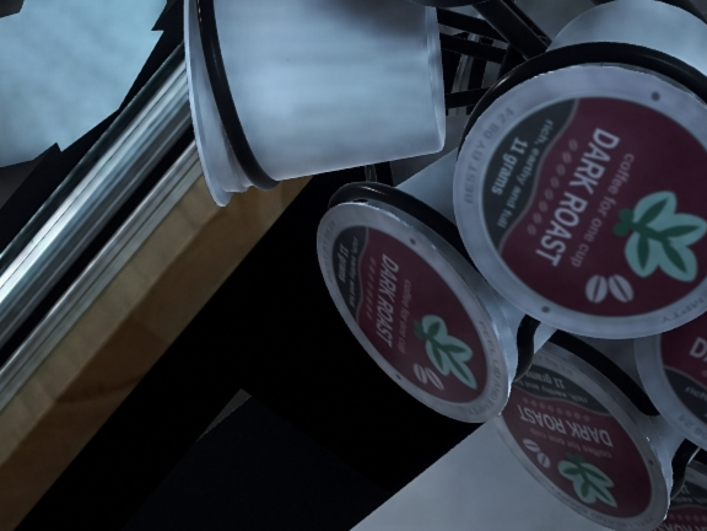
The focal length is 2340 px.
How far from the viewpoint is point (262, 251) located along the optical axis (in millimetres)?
1077

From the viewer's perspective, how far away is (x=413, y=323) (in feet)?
1.46

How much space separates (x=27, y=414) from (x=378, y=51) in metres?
0.59

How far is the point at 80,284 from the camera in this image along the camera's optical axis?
100.8 cm

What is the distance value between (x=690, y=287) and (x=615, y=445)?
8.9 cm

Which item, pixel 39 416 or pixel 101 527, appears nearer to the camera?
pixel 39 416

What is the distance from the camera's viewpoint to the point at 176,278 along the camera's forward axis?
39.60 inches

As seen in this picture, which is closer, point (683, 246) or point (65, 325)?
point (683, 246)

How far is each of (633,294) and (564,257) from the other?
0.044ft

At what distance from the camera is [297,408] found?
1.14 meters

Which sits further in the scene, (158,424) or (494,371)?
(158,424)

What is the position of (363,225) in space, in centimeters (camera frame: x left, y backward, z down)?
(-0.2, -43.7, -0.7)

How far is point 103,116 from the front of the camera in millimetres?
994

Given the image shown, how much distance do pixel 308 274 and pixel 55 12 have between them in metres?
0.20

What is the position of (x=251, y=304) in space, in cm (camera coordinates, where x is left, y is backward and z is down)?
(4.8, -108.8, 1.8)

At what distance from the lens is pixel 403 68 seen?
0.44m

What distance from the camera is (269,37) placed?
445 mm

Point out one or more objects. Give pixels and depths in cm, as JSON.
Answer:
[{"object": "coffee pod", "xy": [403, 326], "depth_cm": 44.7}]
